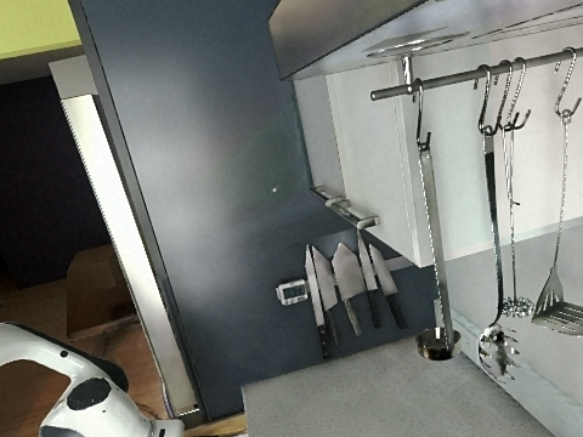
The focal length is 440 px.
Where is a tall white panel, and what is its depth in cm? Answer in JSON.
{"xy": [123, 236], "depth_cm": 113.1}
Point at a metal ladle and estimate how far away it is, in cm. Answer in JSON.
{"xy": [436, 344], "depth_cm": 59.6}
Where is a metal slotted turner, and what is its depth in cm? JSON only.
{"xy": [558, 290], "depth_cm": 61.0}
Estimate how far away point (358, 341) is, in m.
1.35
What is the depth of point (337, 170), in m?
0.90
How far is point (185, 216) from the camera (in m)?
1.13
